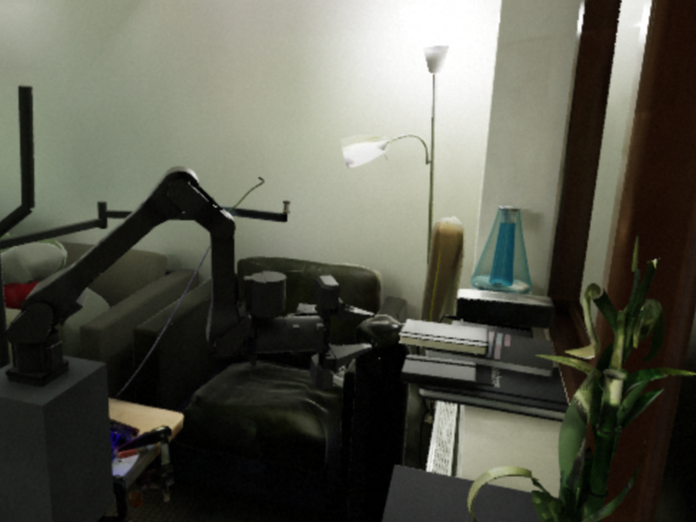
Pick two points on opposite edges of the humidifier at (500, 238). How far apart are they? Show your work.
Real size ≈ 17.1 cm
Endpoints: (500, 205), (500, 291)
Apparent size = 291 − 205 = 86 px
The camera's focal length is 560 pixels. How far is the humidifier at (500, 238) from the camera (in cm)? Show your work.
Distance from the camera = focal length × real size / apparent size = 560 × 17.1 / 86 = 111.3 cm
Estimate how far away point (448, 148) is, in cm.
227.7
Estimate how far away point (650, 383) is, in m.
0.484
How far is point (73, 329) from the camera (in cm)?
210.9
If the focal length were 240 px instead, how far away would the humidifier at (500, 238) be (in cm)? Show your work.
Distance from the camera = focal length × real size / apparent size = 240 × 17.1 / 86 = 47.7 cm
